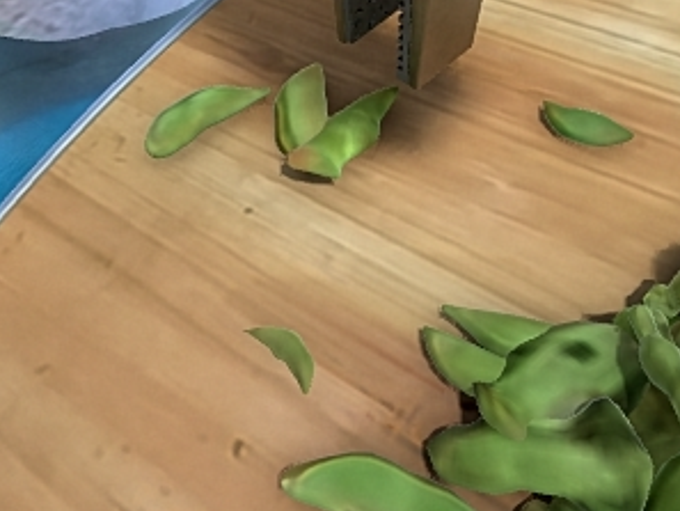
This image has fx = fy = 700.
How far back from the lens is the pod shell at column 317, row 159?
[A] 0.838 m
[B] 0.206 m
[C] 0.415 m
[B] 0.206 m
Tell me how far it is between the green pod at column 610, row 475 and the pod shell at column 317, row 159.
[A] 0.220 m
[B] 0.048 m
[C] 0.102 m
[D] 0.022 m
[C] 0.102 m
Checking: how far is the green pod at column 610, row 475 from my camera right now?
[A] 1.118 m
[B] 0.301 m
[C] 0.156 m
[D] 0.580 m
[C] 0.156 m
Of point column 106, row 72 and point column 541, row 415, which sits deeper in the scene?
[A] point column 541, row 415
[B] point column 106, row 72
[B] point column 106, row 72
When you look at this photo, can you tell me which of the two, point column 459, row 28 or point column 415, row 505, is positioned farther away from the camera that took it?
[A] point column 415, row 505
[B] point column 459, row 28
[B] point column 459, row 28
What distance is point column 436, row 505 from the camera at?
[A] 0.110 m
[B] 0.376 m
[C] 0.250 m
[D] 0.165 m
[D] 0.165 m
In this image, is point column 520, row 480 over 0.3 m away from the camera?
[A] Yes
[B] No
[B] No
